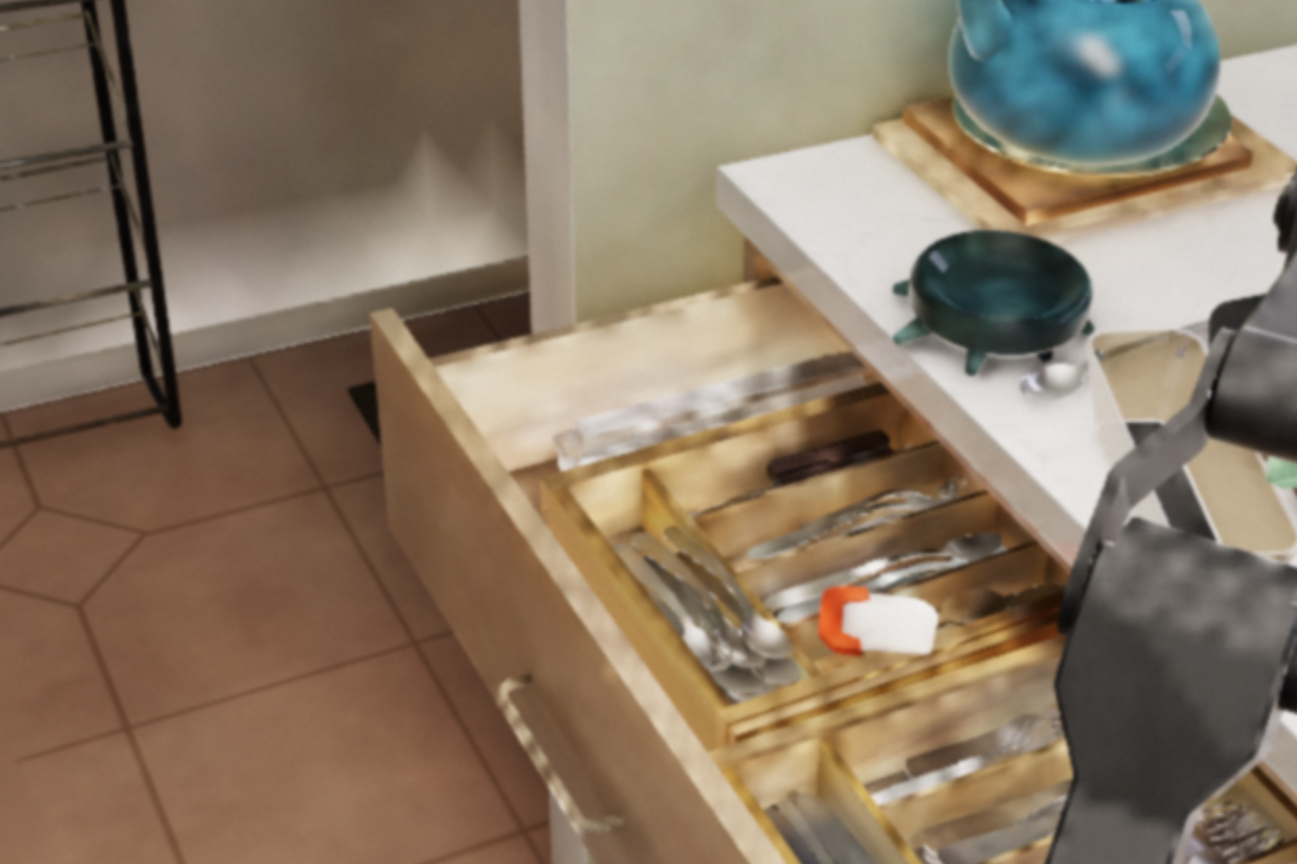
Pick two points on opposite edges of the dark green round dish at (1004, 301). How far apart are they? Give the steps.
Actual size: about 12.2 cm
Opposite edges: (910, 303), (1091, 303)
Size in the image = 1091 - 910 = 181 px
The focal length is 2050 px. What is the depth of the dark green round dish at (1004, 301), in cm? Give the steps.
Depth = focal length * actual size / size in the image = 2050 * 12.2 / 181 = 138.2 cm
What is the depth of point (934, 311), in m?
1.372
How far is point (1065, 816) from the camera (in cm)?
66.4
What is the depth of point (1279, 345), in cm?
68.4
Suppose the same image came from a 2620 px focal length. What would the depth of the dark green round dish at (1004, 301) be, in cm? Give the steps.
Depth = focal length * actual size / size in the image = 2620 * 12.2 / 181 = 176.6 cm
